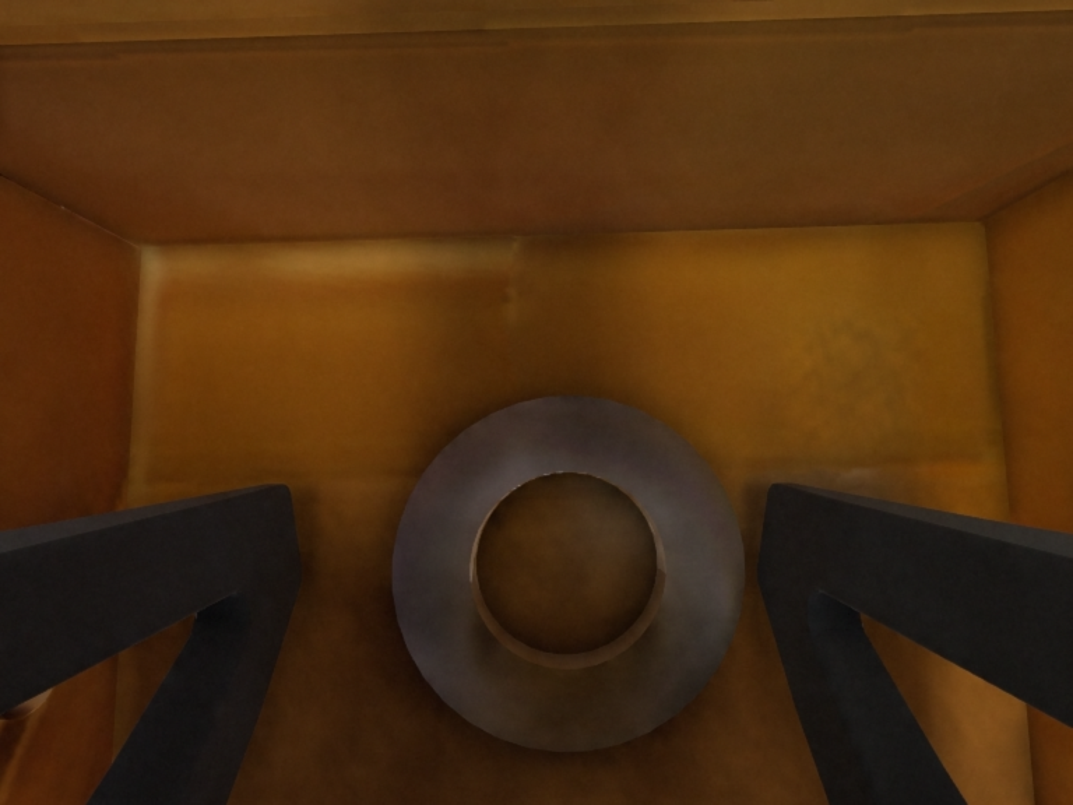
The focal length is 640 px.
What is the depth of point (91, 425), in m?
0.084
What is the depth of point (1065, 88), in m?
0.060
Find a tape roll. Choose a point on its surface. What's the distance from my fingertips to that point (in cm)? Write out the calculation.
Where the fingertips would meet: at (529, 530), depth ≈ 8.2 cm
Tape roll: at (692, 521), depth ≈ 8.3 cm
Forward = object depth − fingertip depth = 8.3 − 8.2 = 0.1 cm
Right of the fingertips ≈ 2.1 cm
Down from the fingertips ≈ -0.1 cm
Total distance = √(forward² + right² + down²) = √(0.1² + 2.1² + (-0.1)²) = 2.1 cm
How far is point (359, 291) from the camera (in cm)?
9.3
